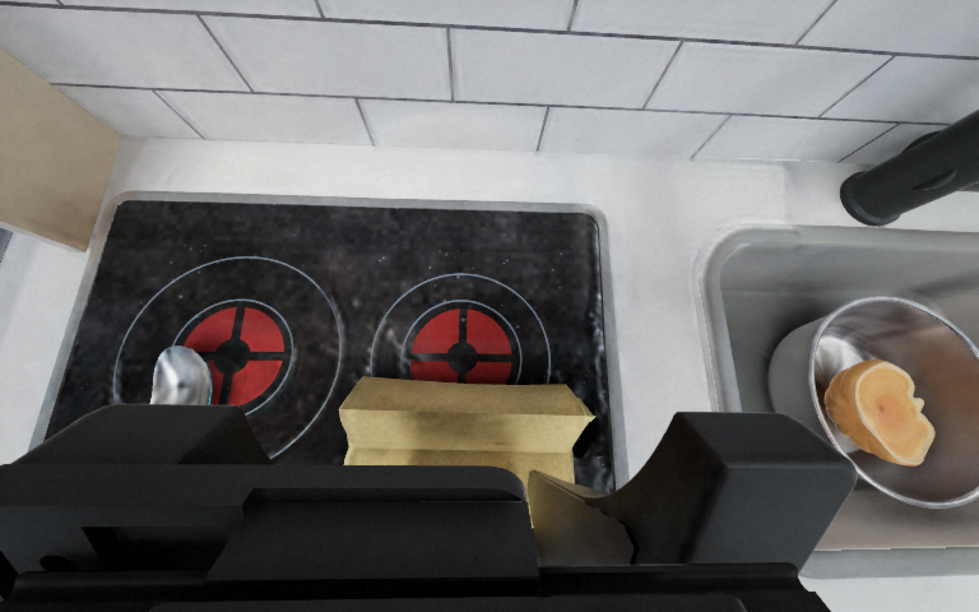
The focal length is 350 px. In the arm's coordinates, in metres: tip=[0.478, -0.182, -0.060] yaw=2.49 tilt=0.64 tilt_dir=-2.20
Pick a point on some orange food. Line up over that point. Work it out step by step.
Orange food: pixel (880, 403)
Spot straight below the gripper: (464, 473)
Offset right in the image ≈ 0.255 m
Offset up in the image ≈ 0.033 m
Image right, in the arm's axes = (cos(yaw), sin(yaw)) = (cos(2.49), sin(2.49)) = (-0.795, 0.606)
Image up, in the arm's axes = (-sin(yaw), cos(yaw)) = (-0.606, -0.795)
Move = offset right * image right + offset up * image up = 0.255 * (-0.795, 0.606) + 0.033 * (-0.606, -0.795) = (-0.223, 0.128) m
Goal = tip + move = (0.478, -0.182) + (-0.223, 0.128) = (0.255, -0.054) m
Length of the move = sqrt((-0.223)^2 + 0.128^2) = 0.257 m
Lined up already (within 0.02 m)? 0.257 >= 0.02, so no
